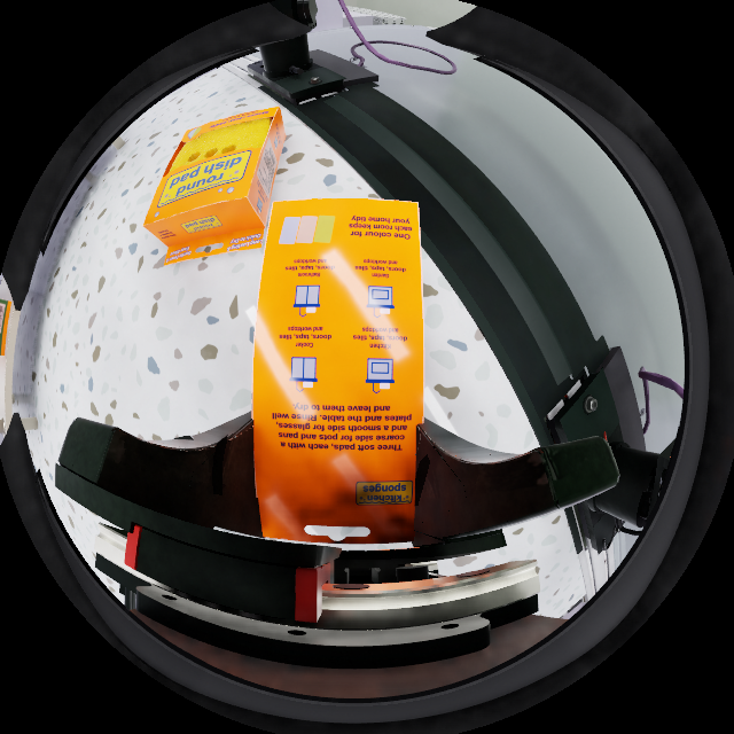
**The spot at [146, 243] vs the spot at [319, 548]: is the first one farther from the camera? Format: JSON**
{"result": true}

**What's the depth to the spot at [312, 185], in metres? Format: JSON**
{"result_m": 0.181}

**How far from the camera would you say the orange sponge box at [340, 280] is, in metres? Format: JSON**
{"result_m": 0.104}

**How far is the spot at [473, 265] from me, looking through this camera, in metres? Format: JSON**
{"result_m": 0.181}

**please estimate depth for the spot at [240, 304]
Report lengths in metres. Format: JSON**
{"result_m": 0.172}

